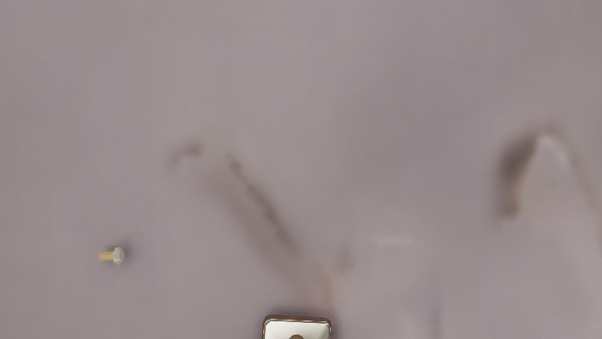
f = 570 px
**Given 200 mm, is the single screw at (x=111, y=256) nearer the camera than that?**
yes

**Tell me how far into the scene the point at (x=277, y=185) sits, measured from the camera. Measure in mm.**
Around 140 mm.

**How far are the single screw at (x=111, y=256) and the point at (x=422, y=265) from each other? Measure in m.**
I'd say 0.077 m.

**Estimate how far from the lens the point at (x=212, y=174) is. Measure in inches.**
It's 5.5 in away.

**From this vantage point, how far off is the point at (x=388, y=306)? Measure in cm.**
About 14.4 cm from the camera.

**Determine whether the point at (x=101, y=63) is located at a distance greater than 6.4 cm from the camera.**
yes

